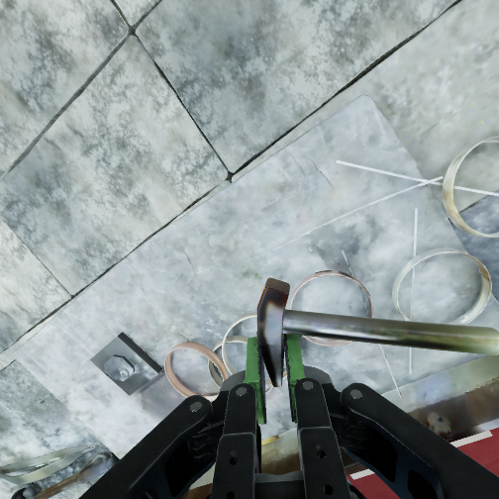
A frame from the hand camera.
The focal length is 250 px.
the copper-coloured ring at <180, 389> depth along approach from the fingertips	6.3 centimeters
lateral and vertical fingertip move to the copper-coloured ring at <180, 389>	left by 8.5 centimeters / down by 9.2 centimeters
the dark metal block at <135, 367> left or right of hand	left
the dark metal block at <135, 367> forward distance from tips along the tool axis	6.8 centimeters
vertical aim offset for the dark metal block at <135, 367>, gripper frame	down by 7.1 centimeters
